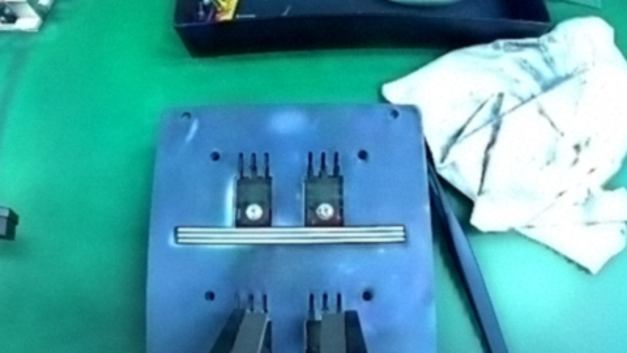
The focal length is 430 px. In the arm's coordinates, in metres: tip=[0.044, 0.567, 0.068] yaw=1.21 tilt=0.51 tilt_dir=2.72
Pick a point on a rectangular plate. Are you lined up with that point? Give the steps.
Rectangular plate: at (264, 134)
Going straight down, the gripper lands at: (297, 334)
Gap right in the picture ≈ -0.016 m
Gap up in the picture ≈ 0.083 m
Picture right, in the arm's axes = (cos(yaw), sin(yaw)) = (cos(1.21), sin(1.21)) = (0.353, 0.936)
Picture up, in the arm's axes = (-sin(yaw), cos(yaw)) = (-0.936, 0.353)
Move = gap right * picture right + gap up * picture up = -0.016 * (0.353, 0.936) + 0.083 * (-0.936, 0.353) = (-0.083, 0.014) m
New position = tip + move = (0.044, 0.567) + (-0.083, 0.014) = (-0.039, 0.581) m
Length of the move = sqrt((-0.083)^2 + 0.014^2) = 0.084 m
Lined up (within 0.02 m)? 0.084 >= 0.02, so no
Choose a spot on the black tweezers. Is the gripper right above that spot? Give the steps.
Black tweezers: at (452, 235)
Going straight down, the gripper lands at: (297, 334)
Gap right in the picture ≈ 0.075 m
Gap up in the picture ≈ 0.045 m
Picture right, in the arm's axes = (cos(yaw), sin(yaw)) = (cos(1.21), sin(1.21)) = (0.353, 0.936)
Picture up, in the arm's axes = (-sin(yaw), cos(yaw)) = (-0.936, 0.353)
Move = gap right * picture right + gap up * picture up = 0.075 * (0.353, 0.936) + 0.045 * (-0.936, 0.353) = (-0.016, 0.086) m
New position = tip + move = (0.044, 0.567) + (-0.016, 0.086) = (0.028, 0.653) m
Length of the move = sqrt((-0.016)^2 + 0.086^2) = 0.087 m
Lined up (within 0.02 m)? 0.087 >= 0.02, so no
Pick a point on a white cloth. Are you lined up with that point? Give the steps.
White cloth: at (490, 110)
Going straight down, the gripper lands at: (297, 334)
Gap right in the picture ≈ 0.104 m
Gap up in the picture ≈ 0.116 m
Picture right, in the arm's axes = (cos(yaw), sin(yaw)) = (cos(1.21), sin(1.21)) = (0.353, 0.936)
Picture up, in the arm's axes = (-sin(yaw), cos(yaw)) = (-0.936, 0.353)
Move = gap right * picture right + gap up * picture up = 0.104 * (0.353, 0.936) + 0.116 * (-0.936, 0.353) = (-0.072, 0.138) m
New position = tip + move = (0.044, 0.567) + (-0.072, 0.138) = (-0.028, 0.705) m
Length of the move = sqrt((-0.072)^2 + 0.138^2) = 0.156 m
Lined up (within 0.02 m)? 0.156 >= 0.02, so no
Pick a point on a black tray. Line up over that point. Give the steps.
Black tray: at (490, 8)
Going straight down, the gripper lands at: (297, 334)
Gap right in the picture ≈ 0.122 m
Gap up in the picture ≈ 0.200 m
Picture right, in the arm's axes = (cos(yaw), sin(yaw)) = (cos(1.21), sin(1.21)) = (0.353, 0.936)
Picture up, in the arm's axes = (-sin(yaw), cos(yaw)) = (-0.936, 0.353)
Move = gap right * picture right + gap up * picture up = 0.122 * (0.353, 0.936) + 0.200 * (-0.936, 0.353) = (-0.144, 0.185) m
New position = tip + move = (0.044, 0.567) + (-0.144, 0.185) = (-0.100, 0.752) m
Length of the move = sqrt((-0.144)^2 + 0.185^2) = 0.234 m
Lined up to begin with (within 0.02 m)? 0.234 >= 0.02, so no
